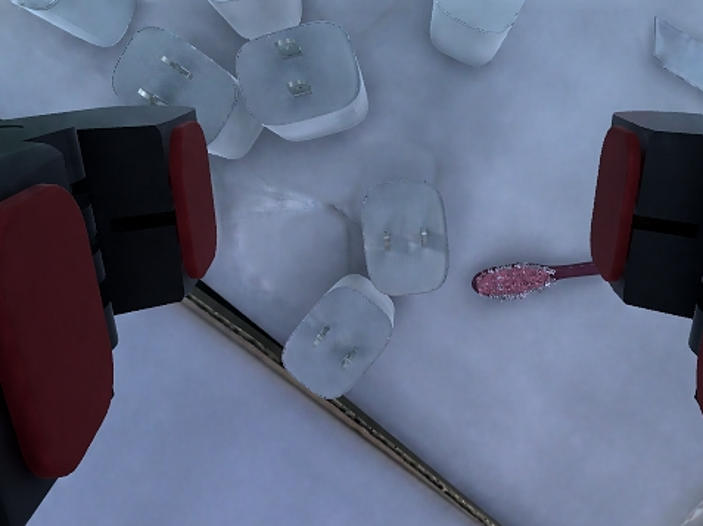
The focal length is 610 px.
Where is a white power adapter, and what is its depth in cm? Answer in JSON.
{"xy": [403, 229], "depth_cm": 21.5}
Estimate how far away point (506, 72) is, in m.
0.251
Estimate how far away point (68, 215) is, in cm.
7.9
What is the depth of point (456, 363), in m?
0.272
